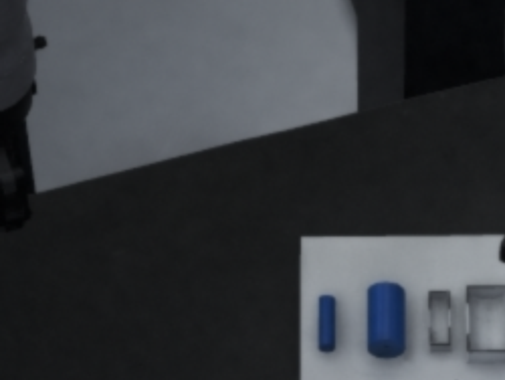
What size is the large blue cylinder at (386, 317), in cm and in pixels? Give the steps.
True size ≈ 6.6 cm
Opposite edges: (386, 281), (386, 357)
Size in pixels = 357 - 281 = 76 px
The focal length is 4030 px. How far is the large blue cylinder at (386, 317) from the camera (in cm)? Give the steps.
Depth = focal length × true size / size in pixels = 4030 × 6.6 / 76 = 350.0 cm
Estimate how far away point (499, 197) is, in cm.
356.4
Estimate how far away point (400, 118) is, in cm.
360.3
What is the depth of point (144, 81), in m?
4.234
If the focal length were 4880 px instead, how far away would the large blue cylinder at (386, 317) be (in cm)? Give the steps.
Depth = focal length × true size / size in pixels = 4880 × 6.6 / 76 = 423.8 cm
